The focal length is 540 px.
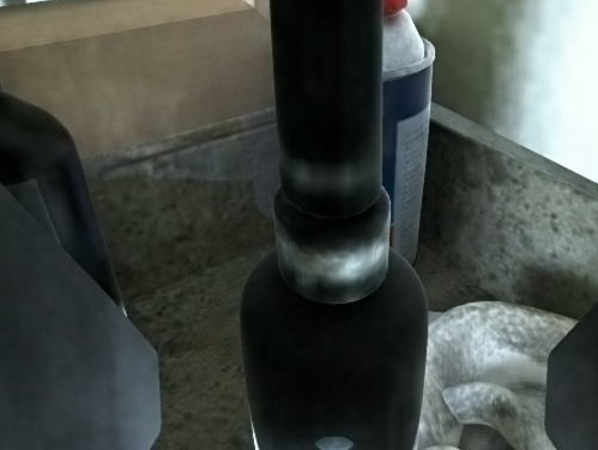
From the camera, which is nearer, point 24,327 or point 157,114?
point 24,327

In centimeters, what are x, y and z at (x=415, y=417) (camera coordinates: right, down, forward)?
(1.5, 2.4, 6.9)

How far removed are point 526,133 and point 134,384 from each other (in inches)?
8.88

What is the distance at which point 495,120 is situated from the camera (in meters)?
0.258

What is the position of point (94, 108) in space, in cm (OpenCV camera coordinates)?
(-8.5, -4.9, 22.9)

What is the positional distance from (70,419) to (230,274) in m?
0.249

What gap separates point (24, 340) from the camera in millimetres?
47

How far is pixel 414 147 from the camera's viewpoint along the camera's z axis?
241 millimetres

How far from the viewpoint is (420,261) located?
0.302 meters

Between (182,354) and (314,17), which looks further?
(182,354)

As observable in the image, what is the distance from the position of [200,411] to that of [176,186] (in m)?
0.105

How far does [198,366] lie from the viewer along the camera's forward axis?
25.2 cm

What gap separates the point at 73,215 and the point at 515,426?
151 mm

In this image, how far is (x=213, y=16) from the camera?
0.766 feet

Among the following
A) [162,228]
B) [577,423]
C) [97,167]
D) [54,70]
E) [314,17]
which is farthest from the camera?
[162,228]

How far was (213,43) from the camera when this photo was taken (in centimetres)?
24.0

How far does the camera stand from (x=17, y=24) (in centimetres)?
20.8

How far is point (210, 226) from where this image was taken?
0.953 ft

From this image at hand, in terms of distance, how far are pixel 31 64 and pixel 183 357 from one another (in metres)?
0.139

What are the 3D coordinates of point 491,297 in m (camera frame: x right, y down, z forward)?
(0.101, 0.038, 0.276)

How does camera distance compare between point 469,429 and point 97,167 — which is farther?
point 97,167

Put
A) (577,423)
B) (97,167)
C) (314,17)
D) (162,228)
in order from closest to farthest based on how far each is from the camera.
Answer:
(314,17) → (577,423) → (97,167) → (162,228)
